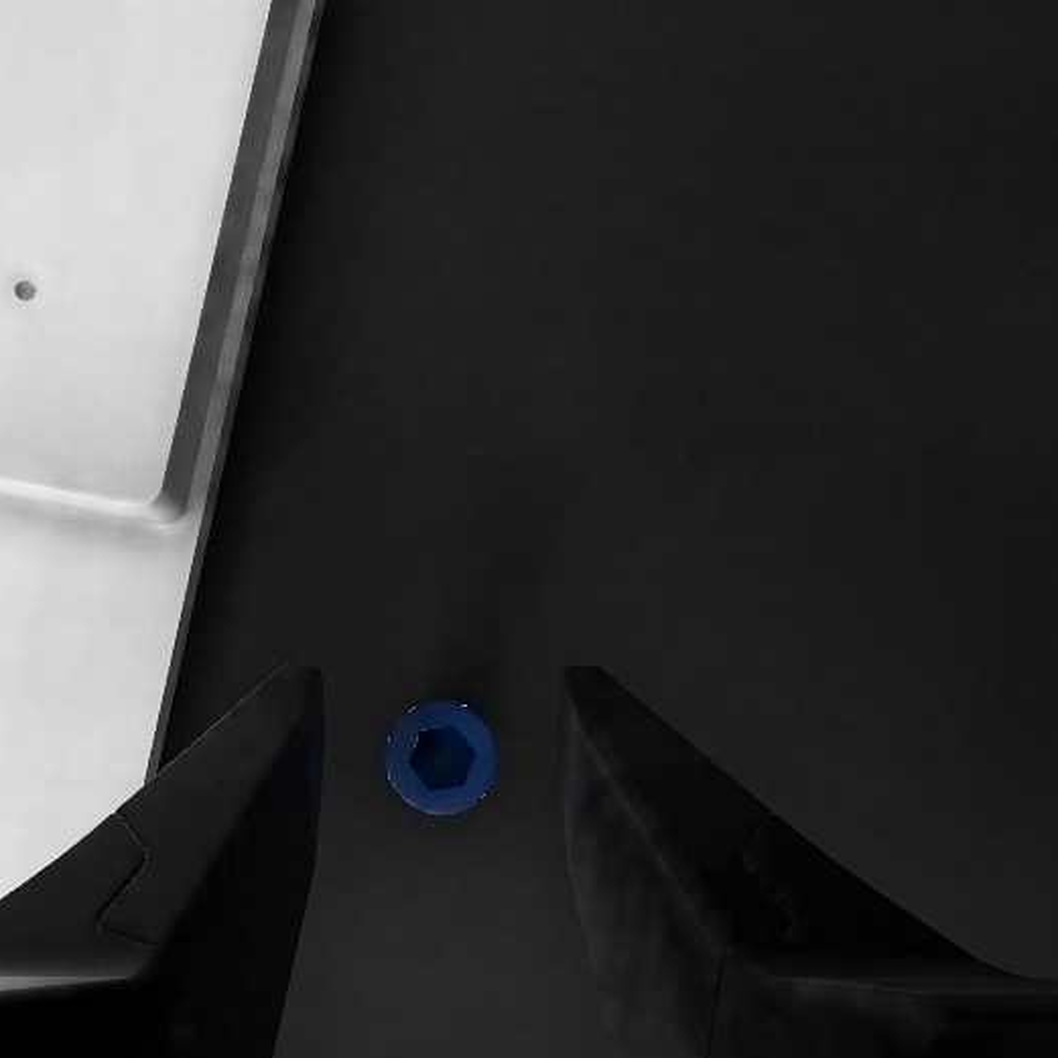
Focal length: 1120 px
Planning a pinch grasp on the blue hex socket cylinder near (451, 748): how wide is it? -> 13 millimetres
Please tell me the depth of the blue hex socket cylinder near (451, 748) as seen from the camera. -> 131 millimetres
